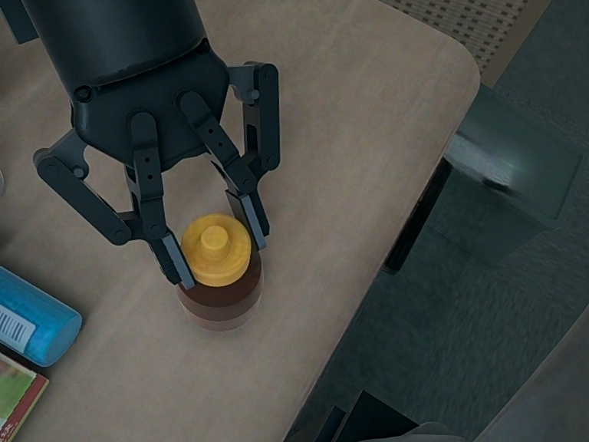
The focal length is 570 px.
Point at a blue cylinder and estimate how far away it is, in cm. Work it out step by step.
Location: (25, 315)
Opposite edges: (10, 348), (43, 292)
Apparent size = sqrt((43 - 10)^2 + (348 - 292)^2) = 65 px
Physical size: about 4.2 cm
Depth = focal length * physical size / apparent size = 570 * 4.2 / 65 = 36.8 cm
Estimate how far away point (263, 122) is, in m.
0.317
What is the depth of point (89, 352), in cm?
41.5
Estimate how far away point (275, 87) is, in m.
0.314
